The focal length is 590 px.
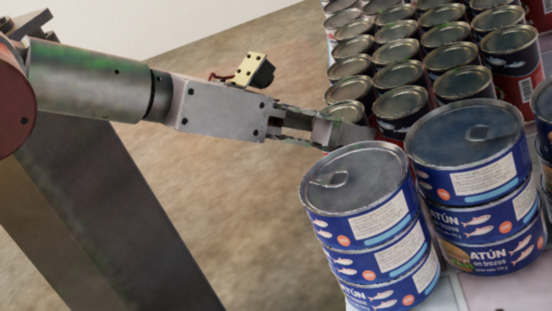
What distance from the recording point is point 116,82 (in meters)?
0.429

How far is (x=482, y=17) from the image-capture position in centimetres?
65.0

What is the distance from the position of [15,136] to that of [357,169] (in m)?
0.250

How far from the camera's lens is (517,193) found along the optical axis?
0.428 metres

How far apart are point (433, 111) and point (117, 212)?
1.761ft

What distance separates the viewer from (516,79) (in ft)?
1.905

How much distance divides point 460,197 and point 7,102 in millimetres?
306

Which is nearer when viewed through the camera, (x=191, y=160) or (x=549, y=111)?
(x=549, y=111)

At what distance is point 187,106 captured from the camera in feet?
1.467

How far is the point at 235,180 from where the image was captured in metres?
1.893

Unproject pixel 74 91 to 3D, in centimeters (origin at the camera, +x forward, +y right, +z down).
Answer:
(41.3, -14.1, -4.5)

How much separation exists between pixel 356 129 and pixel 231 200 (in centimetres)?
127.9

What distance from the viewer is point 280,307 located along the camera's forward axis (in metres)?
1.360

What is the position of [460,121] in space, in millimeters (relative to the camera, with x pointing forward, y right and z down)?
(465, 145, -27)

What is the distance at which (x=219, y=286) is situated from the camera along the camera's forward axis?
150.1cm

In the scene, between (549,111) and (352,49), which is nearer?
(549,111)

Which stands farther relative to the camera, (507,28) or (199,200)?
(199,200)
